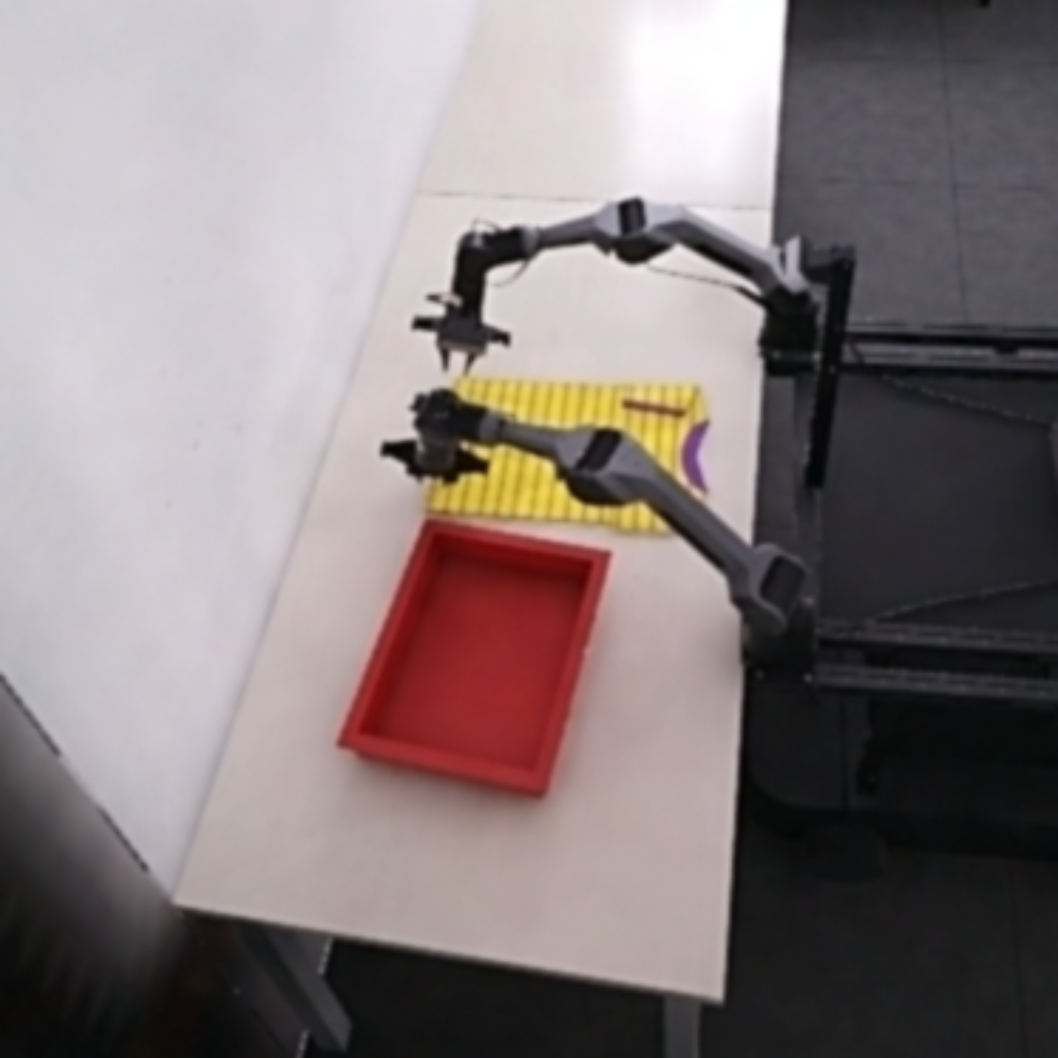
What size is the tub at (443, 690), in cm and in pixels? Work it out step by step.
Physical span: about 28.8 cm
Edges: (383, 626), (578, 679)
Span in the image = sqrt((578 - 383)^2 + (679 - 626)^2) = 202 px
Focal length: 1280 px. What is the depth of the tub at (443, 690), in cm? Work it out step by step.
Distance = focal length * physical span / span in the image = 1280 * 28.8 / 202 = 182.5 cm
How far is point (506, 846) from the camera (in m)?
1.65
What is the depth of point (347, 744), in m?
1.69
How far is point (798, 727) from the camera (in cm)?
231.6
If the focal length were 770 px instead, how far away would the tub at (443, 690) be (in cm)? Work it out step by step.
Distance = focal length * physical span / span in the image = 770 * 28.8 / 202 = 109.8 cm
